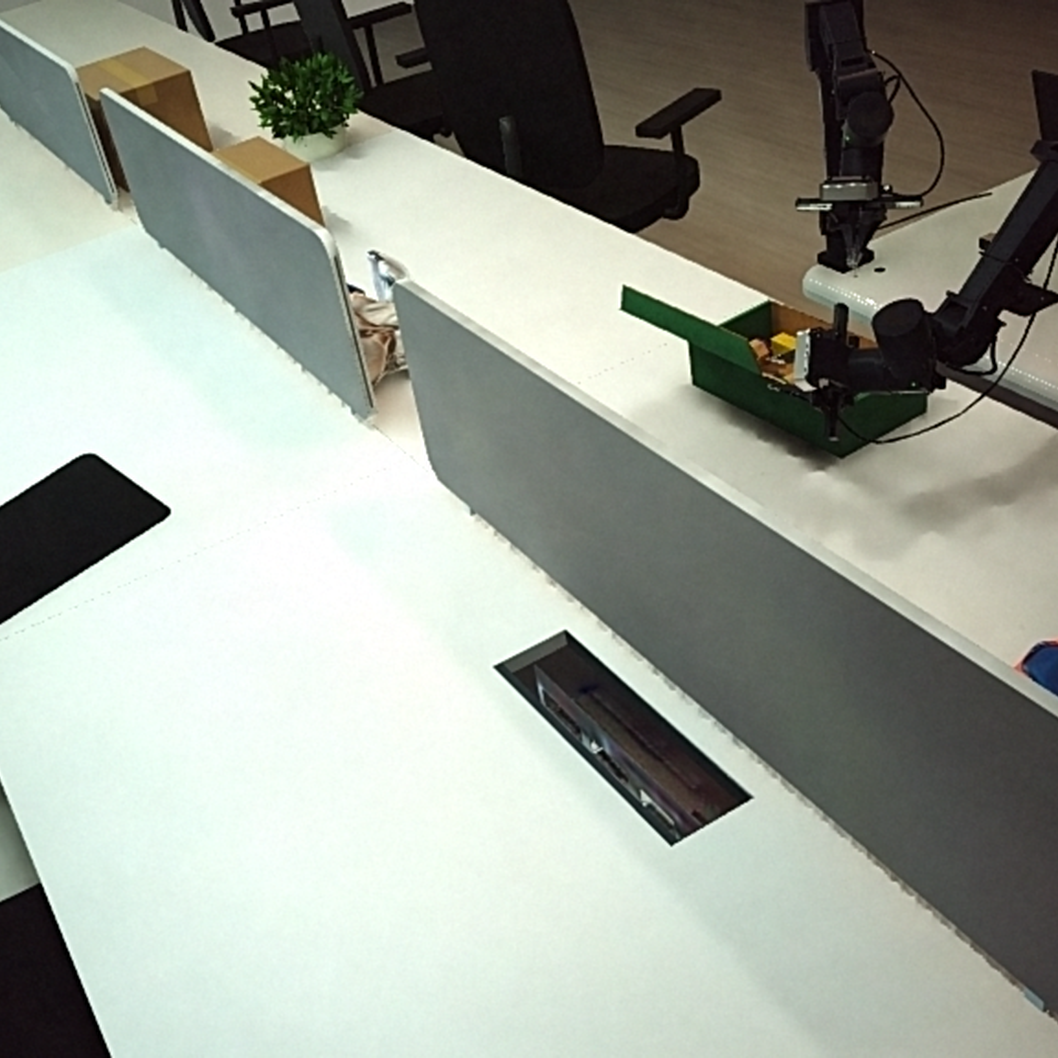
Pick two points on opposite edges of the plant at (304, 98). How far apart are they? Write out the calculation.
Real size ≈ 25.0 cm
Endpoints: (284, 57), (333, 155)
Size in the image = √((333 − 284)² + (155 − 57)²) = 110 px
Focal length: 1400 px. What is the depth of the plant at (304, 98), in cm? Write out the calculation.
Distance from the camera = focal length × real size ÷ size in the image = 1400 × 25.0 ÷ 110 = 318.2 cm
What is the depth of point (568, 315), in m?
2.438
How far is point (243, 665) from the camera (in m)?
1.791
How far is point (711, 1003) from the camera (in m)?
1.260
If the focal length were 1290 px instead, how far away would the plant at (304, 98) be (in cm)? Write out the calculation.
Distance from the camera = focal length × real size ÷ size in the image = 1290 × 25.0 ÷ 110 = 293.2 cm
